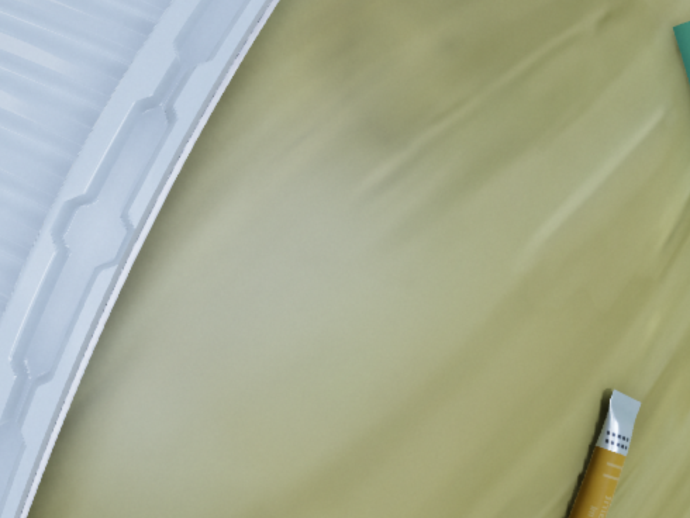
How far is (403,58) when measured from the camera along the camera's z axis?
0.485 feet

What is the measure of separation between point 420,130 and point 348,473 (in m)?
0.098

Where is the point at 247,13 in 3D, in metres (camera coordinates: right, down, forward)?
(-0.021, -0.059, 0.115)

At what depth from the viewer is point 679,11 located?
0.208m

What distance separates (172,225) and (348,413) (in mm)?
67

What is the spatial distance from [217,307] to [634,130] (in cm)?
16.9

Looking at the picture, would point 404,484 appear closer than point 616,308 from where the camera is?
Yes

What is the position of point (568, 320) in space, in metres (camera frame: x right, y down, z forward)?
(0.075, 0.018, 0.167)

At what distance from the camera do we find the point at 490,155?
0.157 metres

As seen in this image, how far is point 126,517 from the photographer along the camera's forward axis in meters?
0.114

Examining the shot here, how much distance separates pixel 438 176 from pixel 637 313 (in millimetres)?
99

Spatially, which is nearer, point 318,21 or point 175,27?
point 175,27

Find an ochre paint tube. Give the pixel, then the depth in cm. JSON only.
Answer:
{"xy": [601, 482], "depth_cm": 16.1}

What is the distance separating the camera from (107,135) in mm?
103

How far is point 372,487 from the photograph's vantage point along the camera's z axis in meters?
0.139

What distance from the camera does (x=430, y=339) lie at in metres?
0.147

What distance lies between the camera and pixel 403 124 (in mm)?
146

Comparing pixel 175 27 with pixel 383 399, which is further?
pixel 383 399
